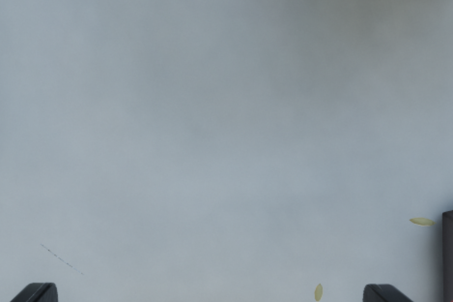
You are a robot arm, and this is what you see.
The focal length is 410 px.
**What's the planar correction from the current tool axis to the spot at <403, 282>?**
78 mm to the right; 14 mm down.

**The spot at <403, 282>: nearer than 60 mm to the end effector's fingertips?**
No.

